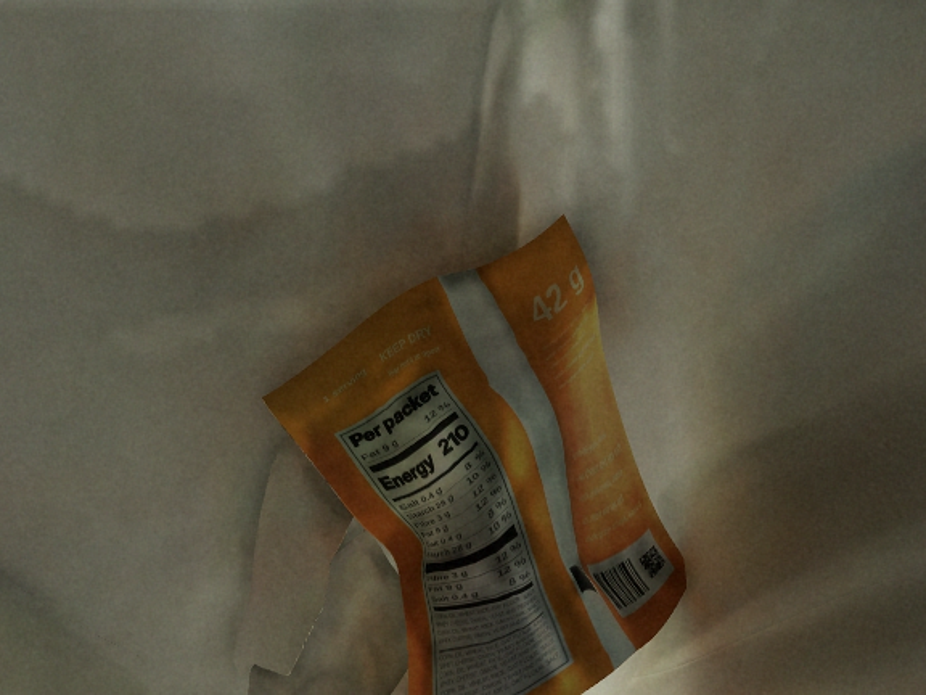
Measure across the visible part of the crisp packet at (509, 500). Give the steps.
Real size ~ 15.4 cm
Opposite edges: (405, 291), (599, 681)
Size in pixels = sqrt((599 - 405)**2 + (681 - 291)**2) = 436 px
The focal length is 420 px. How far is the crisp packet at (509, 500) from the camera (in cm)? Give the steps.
Depth = focal length * real size / size in pixels = 420 * 15.4 / 436 = 14.8 cm
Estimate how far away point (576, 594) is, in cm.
16.0
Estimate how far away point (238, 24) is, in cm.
13.2
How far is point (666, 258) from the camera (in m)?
0.182
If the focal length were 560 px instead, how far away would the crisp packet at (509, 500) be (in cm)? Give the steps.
Depth = focal length * real size / size in pixels = 560 * 15.4 / 436 = 19.8 cm
